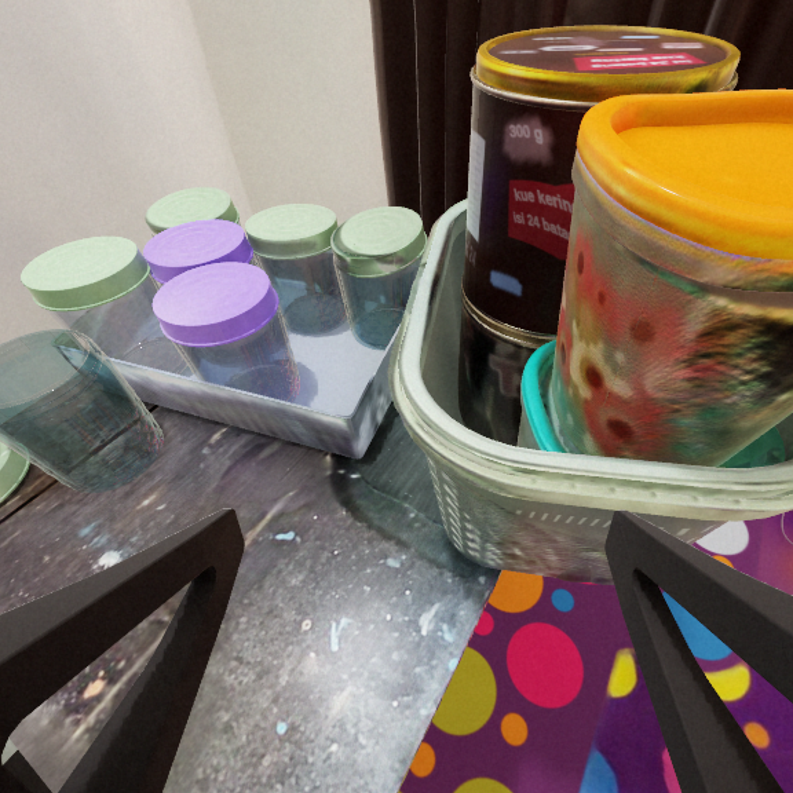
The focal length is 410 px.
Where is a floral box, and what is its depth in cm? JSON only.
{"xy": [661, 303], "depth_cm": 12.6}
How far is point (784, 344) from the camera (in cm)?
12.6
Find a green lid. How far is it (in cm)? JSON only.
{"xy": [51, 285], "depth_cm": 34.0}
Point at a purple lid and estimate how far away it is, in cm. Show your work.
Pixel: (200, 309)
Edge pixels: (159, 323), (270, 286)
Apparent size = √((270 - 159)² + (323 - 286)²) = 117 px
Real size ≈ 8.8 cm
Depth = focal length × real size / apparent size = 410 × 8.8 / 117 = 30.8 cm
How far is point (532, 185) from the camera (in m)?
0.21
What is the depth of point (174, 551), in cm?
8.3
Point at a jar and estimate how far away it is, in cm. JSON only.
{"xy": [58, 416], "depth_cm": 29.4}
